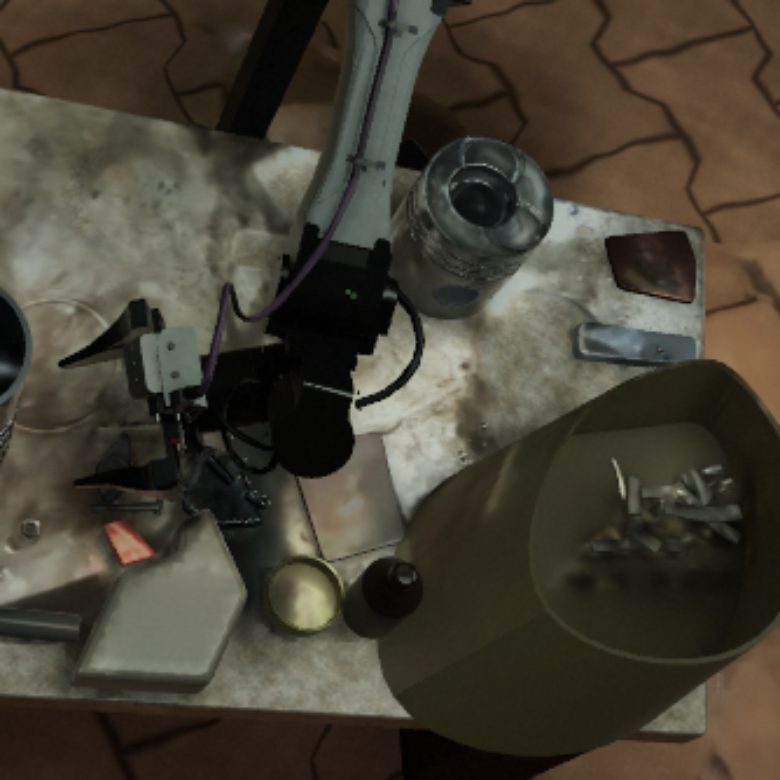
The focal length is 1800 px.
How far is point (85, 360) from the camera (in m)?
1.368
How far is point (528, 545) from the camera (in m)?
1.343
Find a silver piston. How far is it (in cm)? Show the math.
Location: (493, 223)
Opposite edges: (413, 183), (518, 270)
Apparent span = √((518 − 413)² + (270 − 183)²) = 136 px
Physical span ≈ 11.0 cm
Depth = focal length × physical span ÷ apparent span = 1800 × 11.0 ÷ 136 = 145.6 cm
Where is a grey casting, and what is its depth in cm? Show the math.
Location: (145, 631)
Opposite edges: (135, 691), (214, 518)
Apparent span = √((214 − 135)² + (691 − 518)²) = 190 px
Physical span ≈ 14.5 cm
Depth = focal length × physical span ÷ apparent span = 1800 × 14.5 ÷ 190 = 137.4 cm
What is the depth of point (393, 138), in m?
1.252
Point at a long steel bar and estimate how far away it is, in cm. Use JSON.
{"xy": [26, 620], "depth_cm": 135.8}
